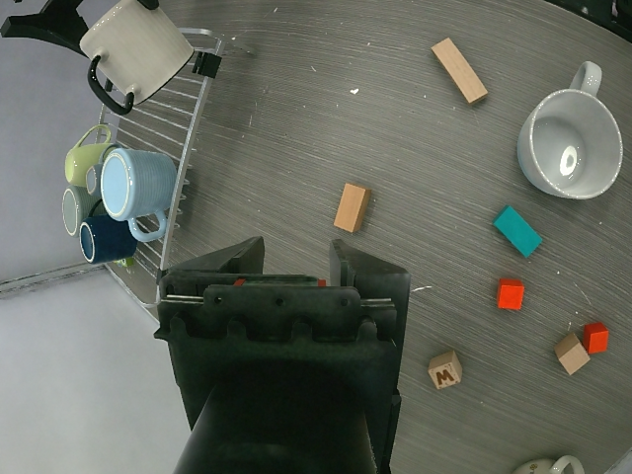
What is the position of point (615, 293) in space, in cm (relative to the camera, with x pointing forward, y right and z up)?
(23.9, 33.3, -6.3)

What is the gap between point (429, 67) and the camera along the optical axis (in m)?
0.302

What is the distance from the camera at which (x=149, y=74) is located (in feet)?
0.805

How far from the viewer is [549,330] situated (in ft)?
0.926

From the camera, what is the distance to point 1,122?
0.369 meters

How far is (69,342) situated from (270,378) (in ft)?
2.098

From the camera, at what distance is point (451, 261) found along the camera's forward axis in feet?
1.073

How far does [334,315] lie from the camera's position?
9.7 centimetres

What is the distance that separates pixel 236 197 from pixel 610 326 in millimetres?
520

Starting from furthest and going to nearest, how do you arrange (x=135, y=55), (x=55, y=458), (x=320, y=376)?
(x=55, y=458) → (x=135, y=55) → (x=320, y=376)

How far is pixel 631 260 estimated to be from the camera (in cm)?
22.6

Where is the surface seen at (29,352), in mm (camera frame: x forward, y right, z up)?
(400, -541, -217)

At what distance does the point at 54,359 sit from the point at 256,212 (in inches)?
18.95

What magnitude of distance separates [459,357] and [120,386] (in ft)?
1.792

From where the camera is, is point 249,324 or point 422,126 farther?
point 422,126

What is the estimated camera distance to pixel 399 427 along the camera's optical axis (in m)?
0.385

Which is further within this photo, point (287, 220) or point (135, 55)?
point (287, 220)

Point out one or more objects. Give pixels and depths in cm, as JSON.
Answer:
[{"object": "wooden cube", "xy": [444, 366], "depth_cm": 31.6}, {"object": "light blue cup", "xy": [156, 175], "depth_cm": 39.4}, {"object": "teal block", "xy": [529, 241], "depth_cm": 26.4}, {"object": "metal dish rack", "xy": [204, 64], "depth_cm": 33.7}, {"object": "white cup", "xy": [140, 49], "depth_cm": 22.6}]
